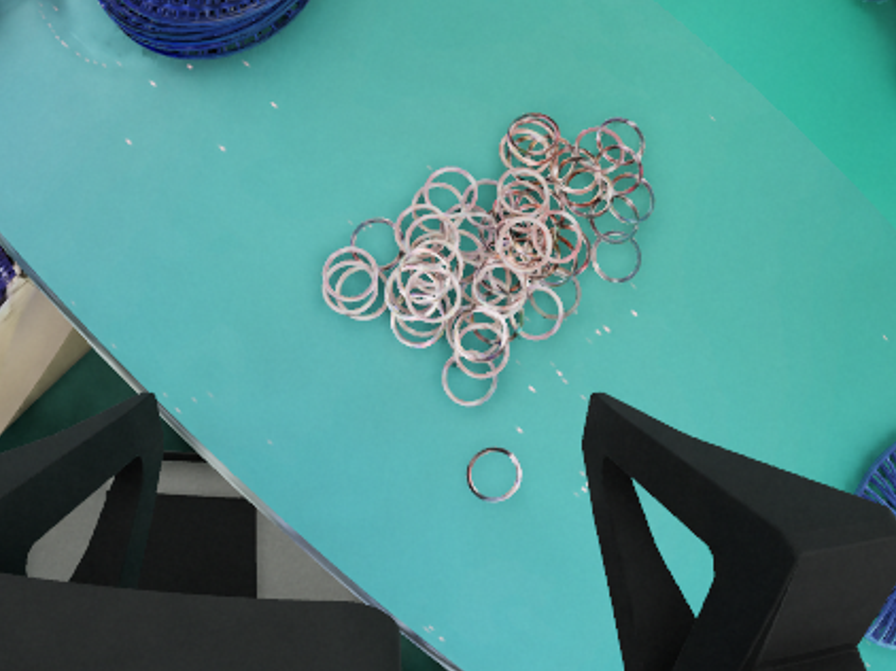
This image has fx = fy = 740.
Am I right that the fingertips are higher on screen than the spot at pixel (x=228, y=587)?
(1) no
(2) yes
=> 2
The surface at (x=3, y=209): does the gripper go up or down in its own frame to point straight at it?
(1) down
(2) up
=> 1
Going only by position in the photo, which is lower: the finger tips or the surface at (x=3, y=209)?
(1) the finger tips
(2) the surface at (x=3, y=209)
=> 1
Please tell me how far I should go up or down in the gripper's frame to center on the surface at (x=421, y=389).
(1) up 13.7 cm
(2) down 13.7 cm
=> 2
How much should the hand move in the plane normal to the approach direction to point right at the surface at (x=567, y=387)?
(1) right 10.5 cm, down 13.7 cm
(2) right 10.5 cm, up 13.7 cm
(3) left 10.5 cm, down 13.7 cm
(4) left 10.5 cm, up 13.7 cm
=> 1
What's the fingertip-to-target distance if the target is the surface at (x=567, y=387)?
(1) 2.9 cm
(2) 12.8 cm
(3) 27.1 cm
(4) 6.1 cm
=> 3
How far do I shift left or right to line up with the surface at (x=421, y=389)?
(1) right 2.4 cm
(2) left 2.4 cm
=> 1
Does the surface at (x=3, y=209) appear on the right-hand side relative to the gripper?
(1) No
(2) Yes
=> 1
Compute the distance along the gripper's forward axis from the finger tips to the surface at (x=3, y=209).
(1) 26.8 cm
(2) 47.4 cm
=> 1
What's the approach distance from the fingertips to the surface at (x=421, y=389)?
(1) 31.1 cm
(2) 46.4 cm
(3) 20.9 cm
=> 3
